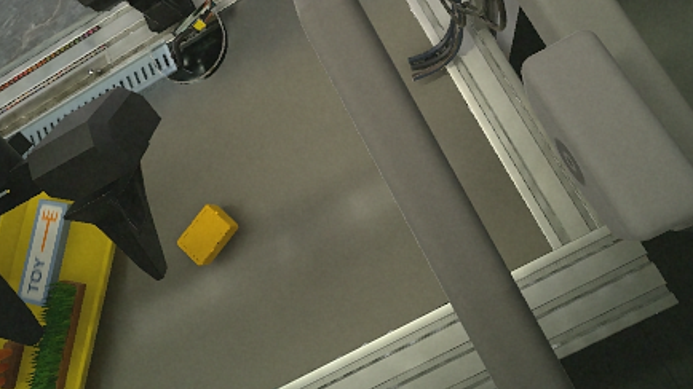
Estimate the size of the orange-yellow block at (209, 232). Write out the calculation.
Actual span ≈ 6.0 cm
Edges: (190, 257), (225, 212)
Span in the image = √((225 - 190)² + (257 - 212)²) = 57 px
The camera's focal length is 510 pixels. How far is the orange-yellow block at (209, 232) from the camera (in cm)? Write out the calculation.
Depth = focal length · actual span / span in the image = 510 · 6.0 / 57 = 53.7 cm
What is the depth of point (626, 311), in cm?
47.9
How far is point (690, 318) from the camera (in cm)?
110.7
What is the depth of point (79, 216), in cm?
23.8
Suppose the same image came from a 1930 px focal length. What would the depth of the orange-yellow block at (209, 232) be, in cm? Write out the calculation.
Depth = focal length · actual span / span in the image = 1930 · 6.0 / 57 = 203.2 cm
